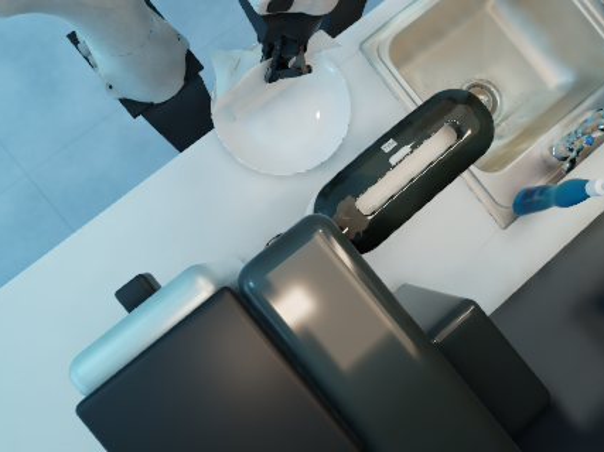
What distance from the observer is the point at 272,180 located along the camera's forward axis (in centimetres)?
65.8

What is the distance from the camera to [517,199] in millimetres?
659

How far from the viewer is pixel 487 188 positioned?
0.682 metres

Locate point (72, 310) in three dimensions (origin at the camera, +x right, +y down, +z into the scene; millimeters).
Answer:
(-408, 150, 621)

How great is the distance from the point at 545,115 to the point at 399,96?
395 mm

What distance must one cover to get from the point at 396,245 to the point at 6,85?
176.3 centimetres

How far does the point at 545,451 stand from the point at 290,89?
65.5 centimetres

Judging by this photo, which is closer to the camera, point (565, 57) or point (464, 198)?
point (464, 198)

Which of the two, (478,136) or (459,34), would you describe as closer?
(478,136)

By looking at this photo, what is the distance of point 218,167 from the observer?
2.144 feet

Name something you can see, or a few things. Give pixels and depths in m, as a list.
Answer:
- glossy black oblong container [362, 177]: 0.477 m
- white sheet [236, 91]: 0.543 m
- black appliance [354, 310]: 0.342 m
- faucet handle [567, 163]: 0.601 m
- blue dish soap bottle [556, 195]: 0.565 m

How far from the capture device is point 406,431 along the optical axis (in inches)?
13.31

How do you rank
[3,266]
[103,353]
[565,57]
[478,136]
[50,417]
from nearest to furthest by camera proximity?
1. [103,353]
2. [478,136]
3. [50,417]
4. [565,57]
5. [3,266]

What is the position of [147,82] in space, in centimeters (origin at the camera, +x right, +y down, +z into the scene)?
(-27.6, -25.8, 62.2)

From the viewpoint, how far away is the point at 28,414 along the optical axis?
60.5 centimetres

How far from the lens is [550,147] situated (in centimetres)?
67.3

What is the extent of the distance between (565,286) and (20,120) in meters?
1.943

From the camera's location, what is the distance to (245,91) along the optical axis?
1.840ft
